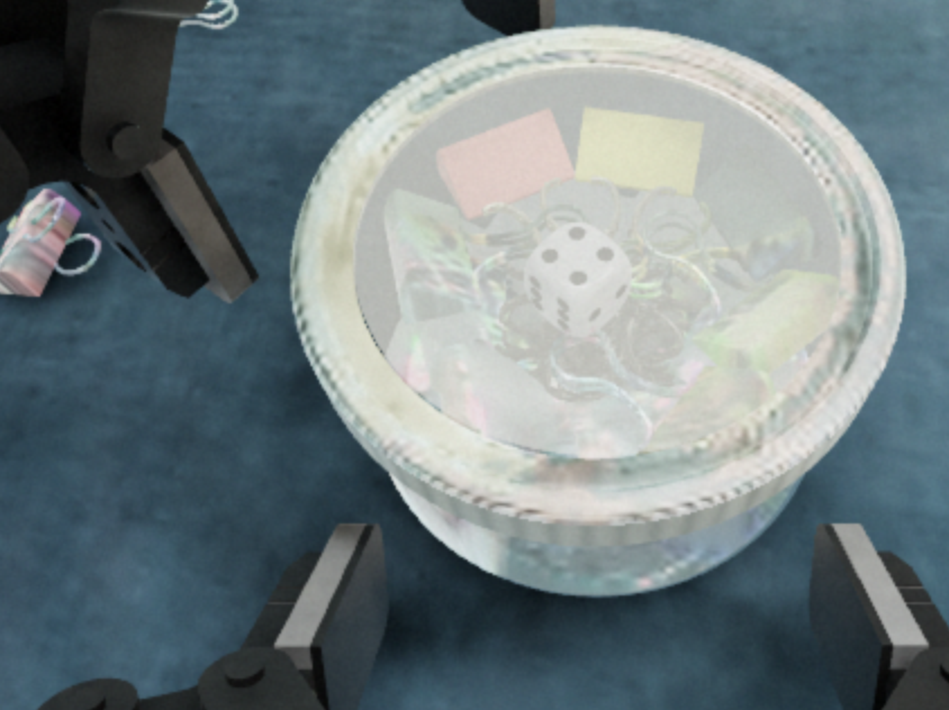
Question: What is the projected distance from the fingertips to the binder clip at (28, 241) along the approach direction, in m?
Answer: 0.065

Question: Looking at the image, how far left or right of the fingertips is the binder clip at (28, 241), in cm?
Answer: left 13.5

